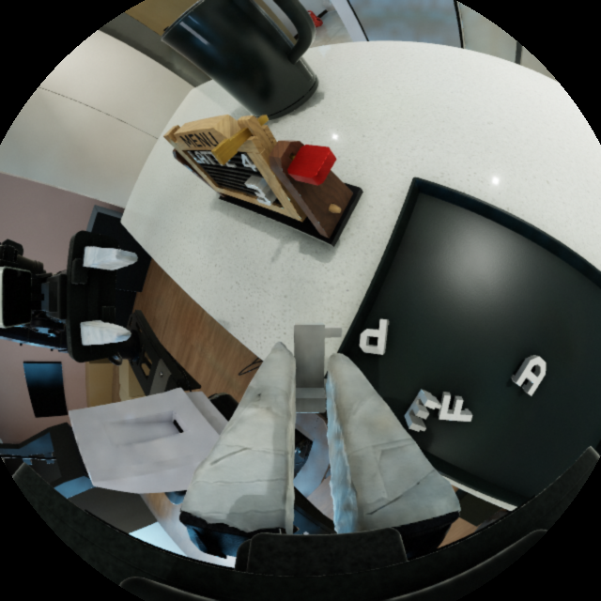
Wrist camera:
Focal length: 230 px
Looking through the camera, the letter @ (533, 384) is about 114 millimeters away.
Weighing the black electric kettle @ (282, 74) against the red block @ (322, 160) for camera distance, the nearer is the red block.
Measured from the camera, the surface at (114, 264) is 127 millimeters away.
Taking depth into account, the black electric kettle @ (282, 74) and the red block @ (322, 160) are 253 millimeters apart.
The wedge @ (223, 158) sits 128 millimeters from the camera.
